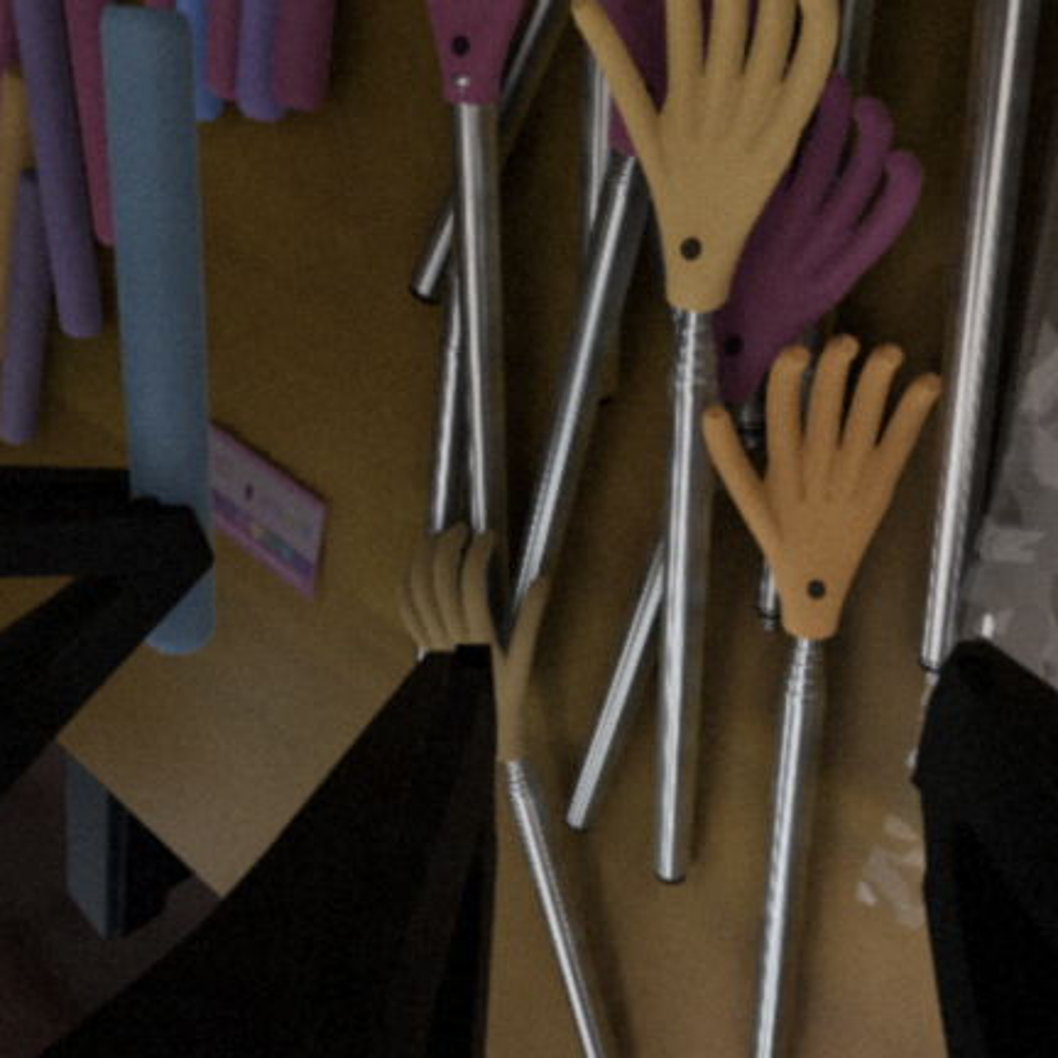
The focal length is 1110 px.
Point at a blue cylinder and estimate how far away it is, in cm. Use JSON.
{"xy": [148, 231], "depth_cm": 17.0}
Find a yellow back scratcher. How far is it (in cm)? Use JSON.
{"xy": [797, 535], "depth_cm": 21.9}
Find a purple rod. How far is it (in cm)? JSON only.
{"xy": [55, 113], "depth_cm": 33.5}
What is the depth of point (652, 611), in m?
0.247
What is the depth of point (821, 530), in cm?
21.9
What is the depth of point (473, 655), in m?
0.085
